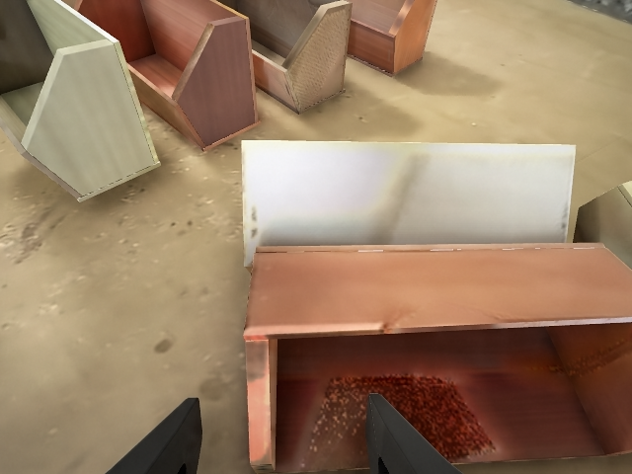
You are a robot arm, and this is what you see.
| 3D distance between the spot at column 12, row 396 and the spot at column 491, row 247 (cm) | 17.3 |
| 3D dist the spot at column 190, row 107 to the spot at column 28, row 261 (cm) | 10.2 |
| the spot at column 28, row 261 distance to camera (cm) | 16.4 |
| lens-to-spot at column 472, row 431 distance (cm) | 12.7 |
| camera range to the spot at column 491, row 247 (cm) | 12.8 |
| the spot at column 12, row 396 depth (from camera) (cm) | 12.9 |
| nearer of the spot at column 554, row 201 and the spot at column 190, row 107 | spot at column 554, row 201 |
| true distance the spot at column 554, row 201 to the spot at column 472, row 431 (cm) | 8.7 |
